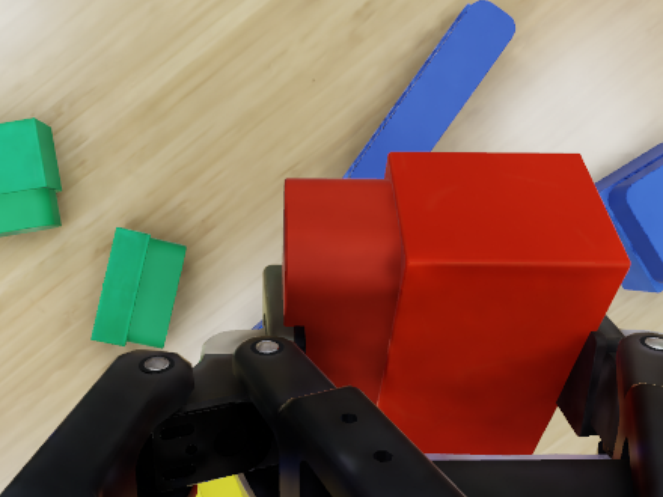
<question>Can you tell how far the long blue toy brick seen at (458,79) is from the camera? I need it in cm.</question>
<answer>39.5 centimeters.</answer>
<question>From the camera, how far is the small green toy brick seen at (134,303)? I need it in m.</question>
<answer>0.389 meters.</answer>
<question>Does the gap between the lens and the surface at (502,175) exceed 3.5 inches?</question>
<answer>Yes.</answer>
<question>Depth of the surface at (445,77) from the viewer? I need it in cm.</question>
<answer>39.5 centimeters.</answer>
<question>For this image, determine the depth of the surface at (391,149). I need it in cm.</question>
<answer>39.2 centimeters.</answer>
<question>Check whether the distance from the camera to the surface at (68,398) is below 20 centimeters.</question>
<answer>No.</answer>
